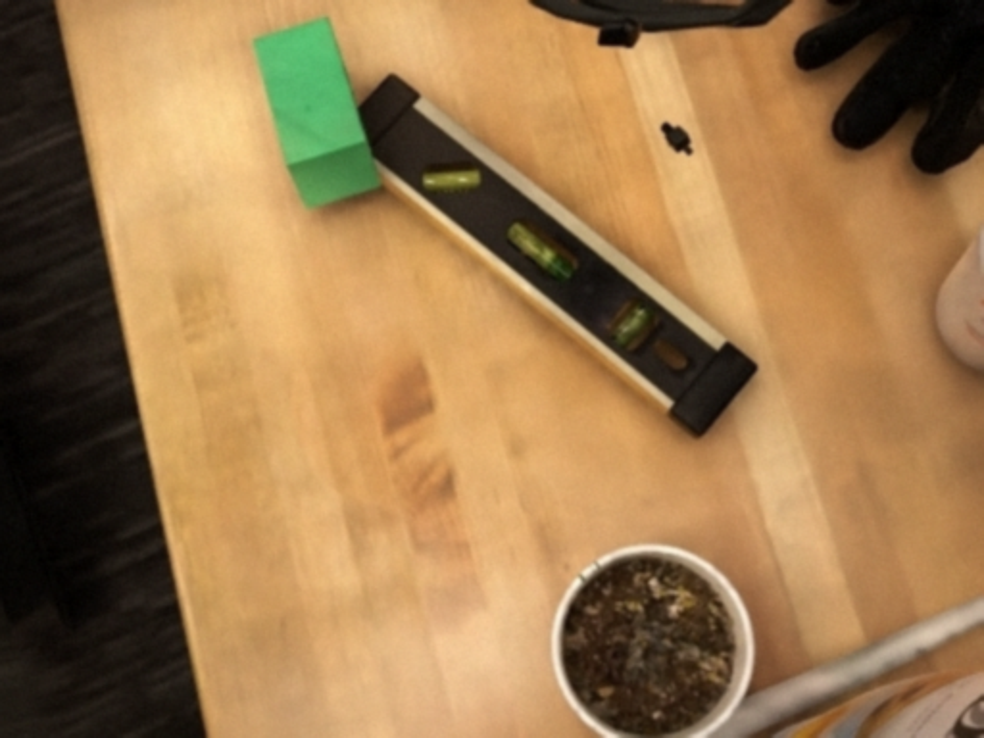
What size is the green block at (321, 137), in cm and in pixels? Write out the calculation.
Physical span ≈ 8.2 cm
Opposite edges: (288, 29), (340, 197)
Apparent span = sqrt((340 - 288)^2 + (197 - 29)^2) = 176 px
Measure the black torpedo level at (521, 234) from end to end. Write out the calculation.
Physical span ≈ 22.1 cm
Opposite edges: (361, 103), (728, 403)
Apparent span = sqrt((728 - 361)^2 + (403 - 103)^2) = 474 px
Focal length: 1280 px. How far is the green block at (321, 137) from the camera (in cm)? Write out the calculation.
Distance = focal length * physical span / apparent span = 1280 * 8.2 / 176 = 59.6 cm
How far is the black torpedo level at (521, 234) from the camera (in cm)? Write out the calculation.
Distance = focal length * physical span / apparent span = 1280 * 22.1 / 474 = 59.7 cm
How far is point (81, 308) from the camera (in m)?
1.600
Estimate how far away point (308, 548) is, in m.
0.576
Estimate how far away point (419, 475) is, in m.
0.583
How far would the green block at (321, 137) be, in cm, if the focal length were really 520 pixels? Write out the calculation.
Distance = focal length * physical span / apparent span = 520 * 8.2 / 176 = 24.2 cm
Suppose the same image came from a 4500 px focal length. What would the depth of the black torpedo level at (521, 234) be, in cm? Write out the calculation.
Distance = focal length * physical span / apparent span = 4500 * 22.1 / 474 = 209.8 cm
